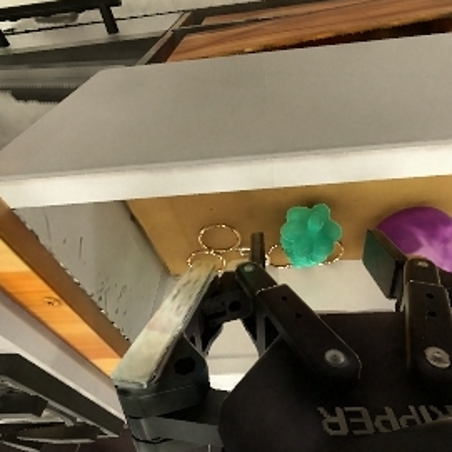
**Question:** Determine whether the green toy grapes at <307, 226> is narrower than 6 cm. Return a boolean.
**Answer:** True

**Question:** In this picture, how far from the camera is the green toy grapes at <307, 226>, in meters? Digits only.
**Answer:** 0.191

